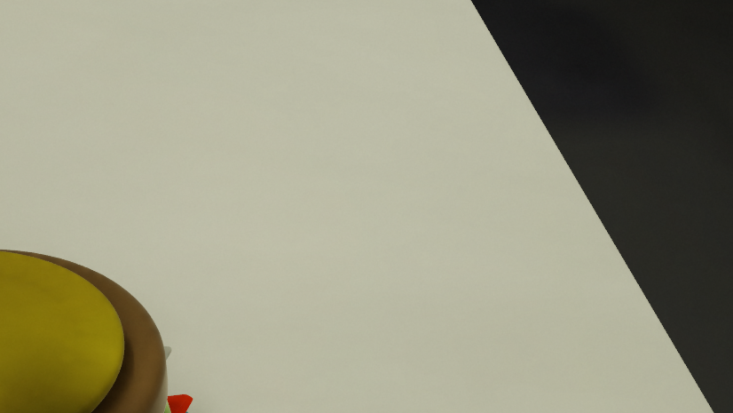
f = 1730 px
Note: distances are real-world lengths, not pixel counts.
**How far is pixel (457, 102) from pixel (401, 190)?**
About 5cm.

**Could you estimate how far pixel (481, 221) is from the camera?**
About 41cm.

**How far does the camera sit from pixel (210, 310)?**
About 37cm.

